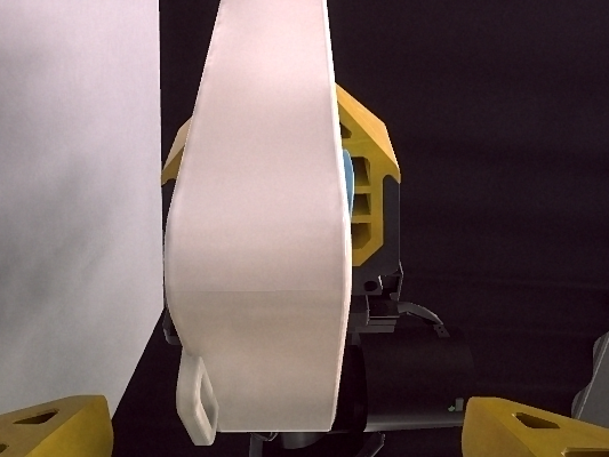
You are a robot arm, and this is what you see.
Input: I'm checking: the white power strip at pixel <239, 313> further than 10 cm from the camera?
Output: no
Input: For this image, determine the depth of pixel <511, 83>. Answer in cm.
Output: around 131.3 cm
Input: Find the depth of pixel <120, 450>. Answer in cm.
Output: around 171.5 cm
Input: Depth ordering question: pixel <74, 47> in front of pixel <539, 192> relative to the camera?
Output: yes
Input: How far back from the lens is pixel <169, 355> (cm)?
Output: around 155.4 cm
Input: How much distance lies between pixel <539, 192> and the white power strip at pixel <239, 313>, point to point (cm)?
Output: around 152.2 cm
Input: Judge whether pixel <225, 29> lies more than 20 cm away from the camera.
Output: no
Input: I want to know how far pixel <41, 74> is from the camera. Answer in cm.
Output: around 26.1 cm
